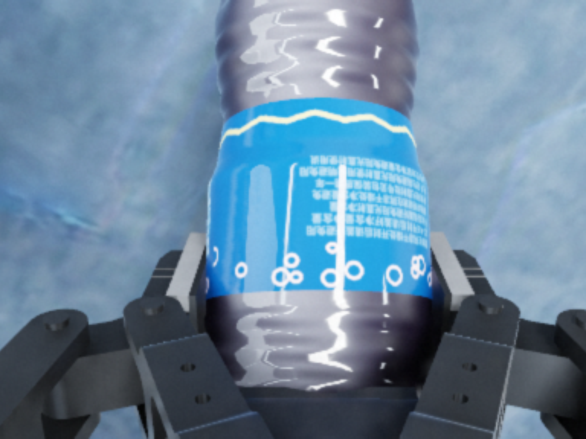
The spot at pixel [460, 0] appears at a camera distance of 26.3 cm.
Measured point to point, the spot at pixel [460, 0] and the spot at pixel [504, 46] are 2.7 cm apart.
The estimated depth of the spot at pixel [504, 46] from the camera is 27.4 cm.
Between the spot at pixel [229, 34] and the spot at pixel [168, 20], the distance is 8.7 cm.
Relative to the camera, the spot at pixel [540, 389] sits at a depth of 13.9 cm.
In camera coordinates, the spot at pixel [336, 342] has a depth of 13.9 cm.
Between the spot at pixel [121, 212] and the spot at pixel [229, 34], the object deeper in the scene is the spot at pixel [121, 212].
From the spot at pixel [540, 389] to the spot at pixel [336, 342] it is 4.3 cm.
